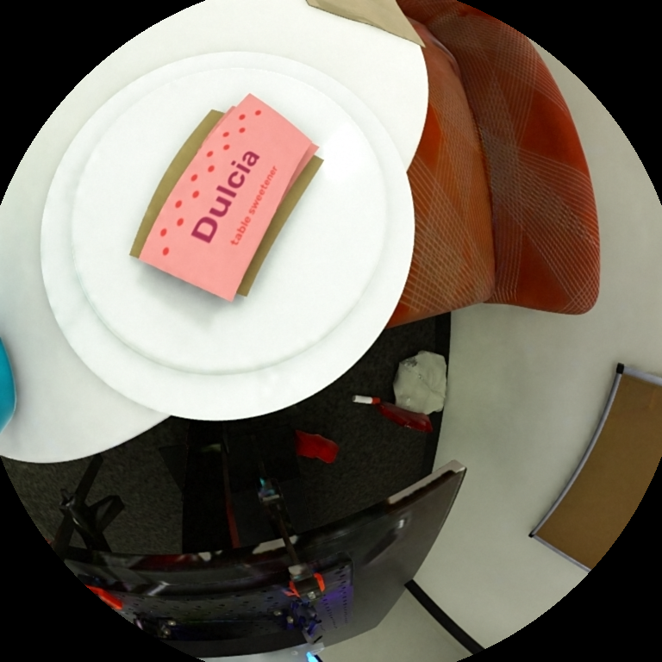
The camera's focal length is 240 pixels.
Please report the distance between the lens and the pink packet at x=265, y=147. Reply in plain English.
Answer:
5.8 centimetres.
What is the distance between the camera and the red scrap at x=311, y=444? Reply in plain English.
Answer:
Close to 85.6 centimetres.
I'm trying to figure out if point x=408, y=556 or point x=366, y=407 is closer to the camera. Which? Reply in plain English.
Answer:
Should be point x=408, y=556.
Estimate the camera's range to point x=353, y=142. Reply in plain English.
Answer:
I'd say 8.4 centimetres.
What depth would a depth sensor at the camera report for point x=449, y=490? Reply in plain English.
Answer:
Around 21.3 centimetres.
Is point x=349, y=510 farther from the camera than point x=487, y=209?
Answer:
yep
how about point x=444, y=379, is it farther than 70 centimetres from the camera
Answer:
yep
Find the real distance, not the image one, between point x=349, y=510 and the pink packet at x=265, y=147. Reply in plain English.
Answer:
Just about 163.5 centimetres.
